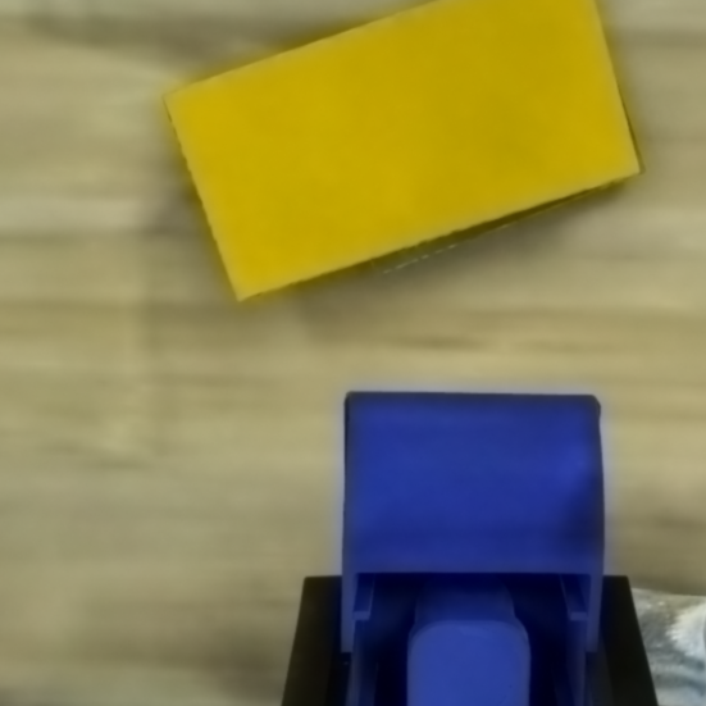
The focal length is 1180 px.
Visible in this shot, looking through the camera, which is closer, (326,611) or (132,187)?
(326,611)

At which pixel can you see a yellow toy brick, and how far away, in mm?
[365,132], 177 mm

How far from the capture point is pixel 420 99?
17.5 centimetres

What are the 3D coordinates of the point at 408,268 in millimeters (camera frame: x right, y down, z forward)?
(10, -15, 210)

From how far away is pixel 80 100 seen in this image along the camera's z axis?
0.209 m

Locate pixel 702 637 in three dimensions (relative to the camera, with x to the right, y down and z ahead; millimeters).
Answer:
(62, 50, 201)

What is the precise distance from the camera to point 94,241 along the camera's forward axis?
214mm

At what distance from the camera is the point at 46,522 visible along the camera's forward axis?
22.6cm

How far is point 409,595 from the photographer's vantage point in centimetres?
15.9

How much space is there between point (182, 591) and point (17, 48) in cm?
10.0

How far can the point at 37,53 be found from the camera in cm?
20.8

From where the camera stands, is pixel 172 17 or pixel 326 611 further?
pixel 172 17

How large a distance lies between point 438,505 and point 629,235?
3.39 inches

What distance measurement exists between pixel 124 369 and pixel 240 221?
0.050m

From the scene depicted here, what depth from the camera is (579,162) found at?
0.574 ft

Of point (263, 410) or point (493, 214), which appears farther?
point (263, 410)

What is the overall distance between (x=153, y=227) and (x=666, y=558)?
111mm

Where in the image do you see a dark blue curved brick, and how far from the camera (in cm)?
(464, 609), 14.1 cm

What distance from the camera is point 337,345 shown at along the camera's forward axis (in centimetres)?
21.4
